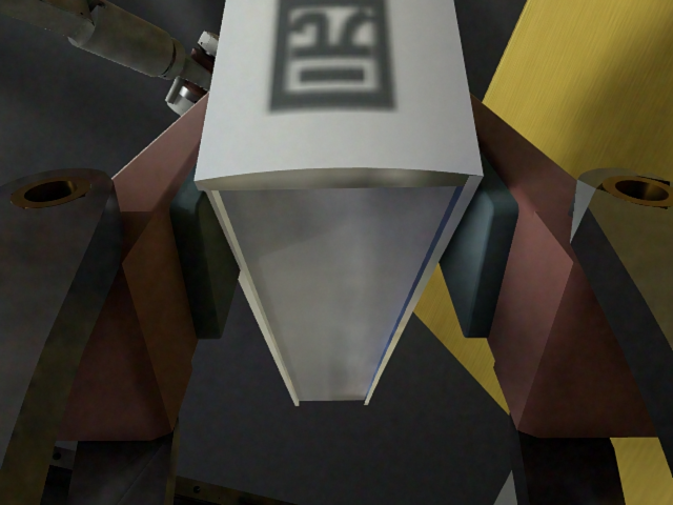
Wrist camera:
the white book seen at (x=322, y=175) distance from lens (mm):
50
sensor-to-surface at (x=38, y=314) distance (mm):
26
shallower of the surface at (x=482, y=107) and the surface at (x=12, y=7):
surface at (x=482, y=107)
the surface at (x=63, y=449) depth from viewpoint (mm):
400
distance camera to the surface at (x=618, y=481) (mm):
47
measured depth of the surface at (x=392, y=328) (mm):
109
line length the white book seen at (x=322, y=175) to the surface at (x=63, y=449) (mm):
454
